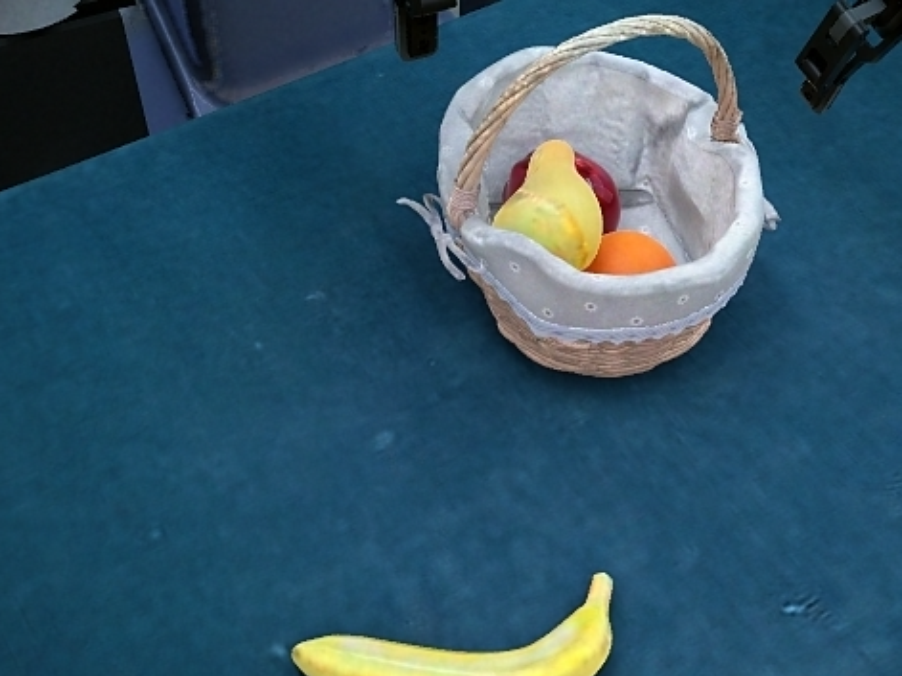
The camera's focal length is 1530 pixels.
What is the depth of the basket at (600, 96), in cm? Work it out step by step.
Actual span ≈ 21.0 cm
Edges: (480, 288), (737, 96)
Span in the image = √((737 − 480)² + (288 − 96)²) = 321 px
Depth = focal length × actual span / span in the image = 1530 × 21.0 / 321 = 100.1 cm
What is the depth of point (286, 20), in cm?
138.5
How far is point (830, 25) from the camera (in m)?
0.90
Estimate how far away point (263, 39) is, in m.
1.39
